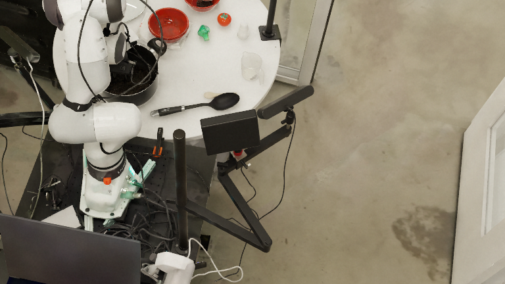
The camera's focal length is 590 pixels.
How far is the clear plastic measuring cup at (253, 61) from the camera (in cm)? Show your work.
True size ≈ 10.9 cm
Endpoints: (253, 52), (253, 80)
Size in pixels = 80 - 52 = 28 px
Distance from the camera = focal length * true size / size in pixels = 590 * 10.9 / 28 = 229.7 cm
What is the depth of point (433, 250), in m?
2.784
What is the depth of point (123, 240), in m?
1.523
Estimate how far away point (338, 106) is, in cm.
316.1
